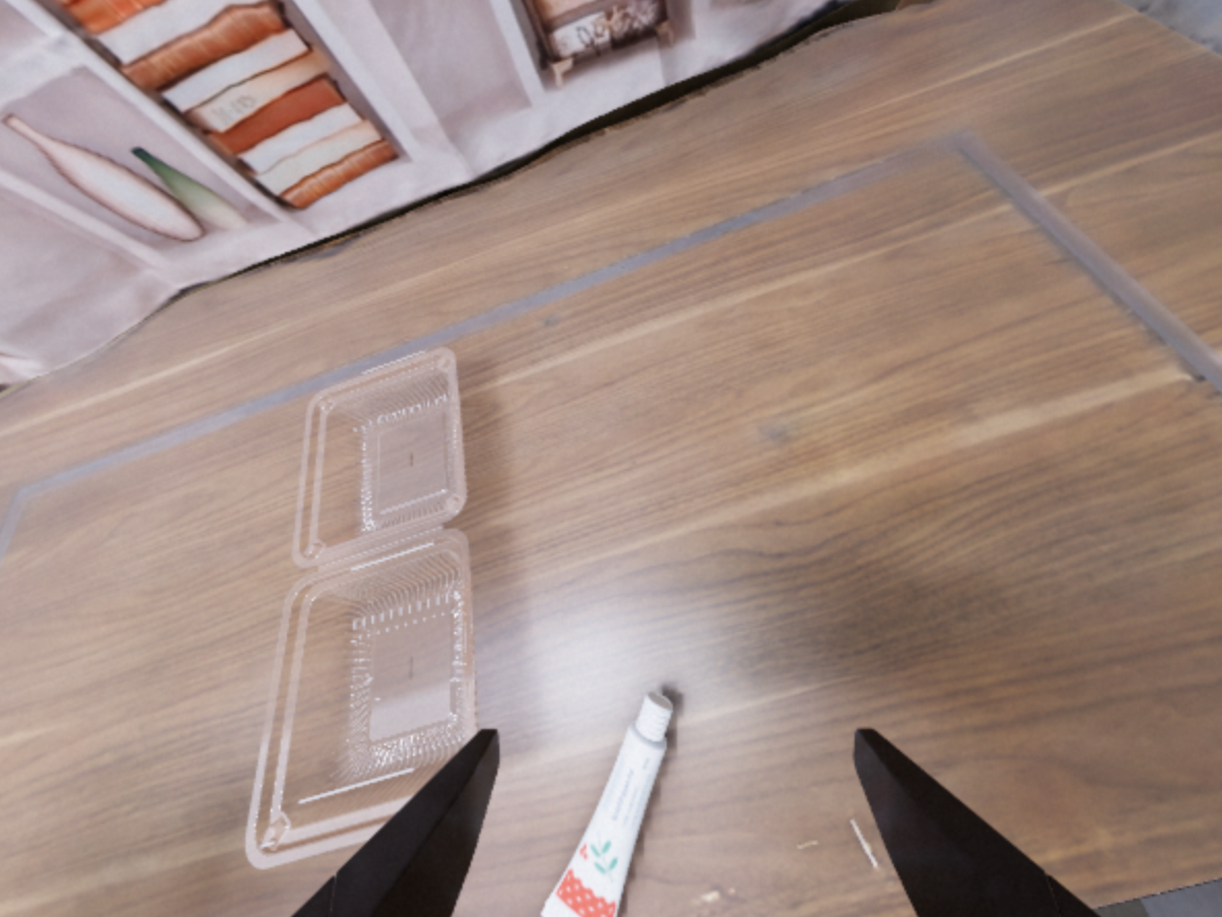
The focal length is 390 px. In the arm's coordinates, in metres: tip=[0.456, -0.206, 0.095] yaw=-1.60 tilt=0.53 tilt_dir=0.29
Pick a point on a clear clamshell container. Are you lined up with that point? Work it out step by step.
Clear clamshell container: pixel (329, 682)
Going straight down, the gripper lands at: (708, 645)
Offset right in the picture ≈ -0.259 m
Offset up in the picture ≈ -0.027 m
Picture right, in the arm's axes = (cos(yaw), sin(yaw)) = (cos(-1.60), sin(-1.60)) = (-0.029, -1.000)
Picture up, in the arm's axes = (-sin(yaw), cos(yaw)) = (1.000, -0.029)
Move = offset right × picture right + offset up × picture up = -0.259 × (-0.029, -1.000) + (-0.027) × (1.000, -0.029) = (-0.019, 0.260) m
Goal = tip + move = (0.456, -0.206) + (-0.019, 0.260) = (0.437, 0.054) m
Distance to move = √((-0.019)² + 0.260²) = 0.261 m
Lined up (within 0.02 m)? 0.261 ≥ 0.02, so no
